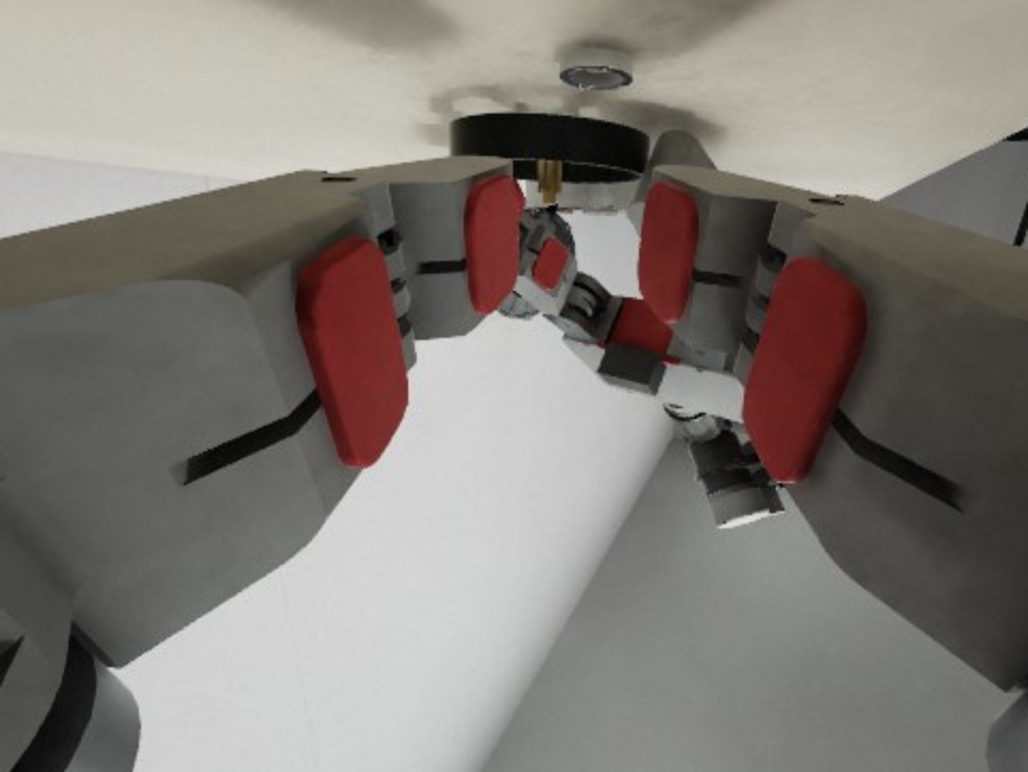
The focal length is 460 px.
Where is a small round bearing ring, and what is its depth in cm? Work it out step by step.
Position in the image: (584, 65)
Edges: (559, 68), (634, 68)
Size in pixels = 634 - 559 = 75 px
Real size ~ 2.0 cm
Distance = focal length * real size / size in pixels = 460 * 2.0 / 75 = 12.3 cm
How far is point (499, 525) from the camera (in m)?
1.53
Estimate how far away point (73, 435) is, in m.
0.04
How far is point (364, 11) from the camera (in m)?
0.11
